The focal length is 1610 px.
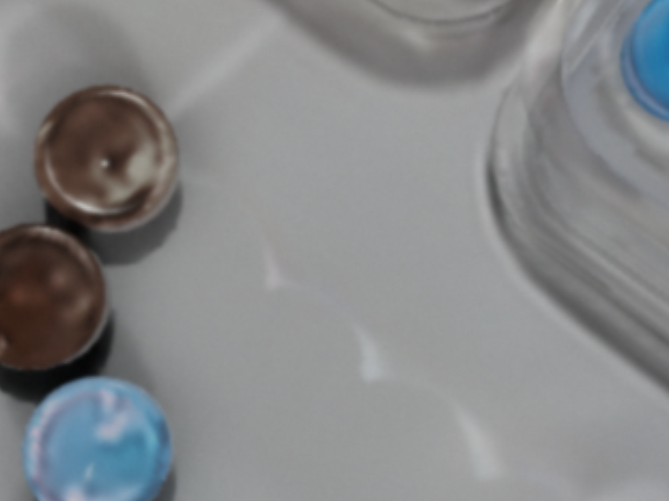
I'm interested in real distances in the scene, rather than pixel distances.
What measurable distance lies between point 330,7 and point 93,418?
0.222ft

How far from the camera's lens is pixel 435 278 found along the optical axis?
0.231 m

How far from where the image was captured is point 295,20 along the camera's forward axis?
0.233 m

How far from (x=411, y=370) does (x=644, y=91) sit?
51 mm

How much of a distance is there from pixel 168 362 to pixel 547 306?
54 mm

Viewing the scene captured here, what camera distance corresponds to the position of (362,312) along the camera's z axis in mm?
231

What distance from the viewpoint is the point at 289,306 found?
23.0cm

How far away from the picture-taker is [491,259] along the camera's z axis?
0.761ft

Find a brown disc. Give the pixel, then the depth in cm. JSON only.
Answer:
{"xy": [37, 304], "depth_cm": 21.7}

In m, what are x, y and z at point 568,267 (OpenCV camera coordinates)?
(0.034, 0.002, 0.232)

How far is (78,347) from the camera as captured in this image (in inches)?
8.54

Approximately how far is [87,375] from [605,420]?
7.4cm

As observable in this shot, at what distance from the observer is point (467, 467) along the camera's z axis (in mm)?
230

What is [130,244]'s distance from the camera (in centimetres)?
23.0

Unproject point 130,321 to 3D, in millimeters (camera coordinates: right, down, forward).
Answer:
(-29, 10, 229)
